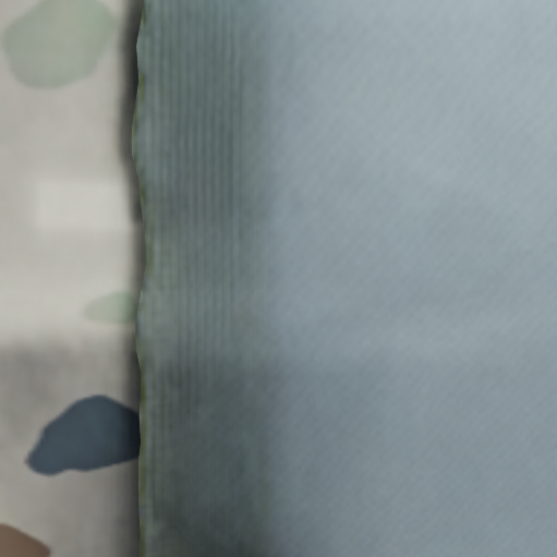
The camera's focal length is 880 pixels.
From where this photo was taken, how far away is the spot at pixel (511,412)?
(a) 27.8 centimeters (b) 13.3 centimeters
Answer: (b) 13.3 centimeters
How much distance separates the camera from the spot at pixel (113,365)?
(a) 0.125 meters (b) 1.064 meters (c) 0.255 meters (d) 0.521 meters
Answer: (a) 0.125 meters
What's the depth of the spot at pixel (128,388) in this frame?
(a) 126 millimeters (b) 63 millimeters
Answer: (a) 126 millimeters
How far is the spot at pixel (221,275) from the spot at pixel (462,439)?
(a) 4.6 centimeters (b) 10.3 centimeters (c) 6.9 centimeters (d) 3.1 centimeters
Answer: (a) 4.6 centimeters
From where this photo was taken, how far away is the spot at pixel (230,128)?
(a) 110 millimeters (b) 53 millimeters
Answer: (a) 110 millimeters
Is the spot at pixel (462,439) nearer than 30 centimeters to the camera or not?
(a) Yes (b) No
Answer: (a) Yes
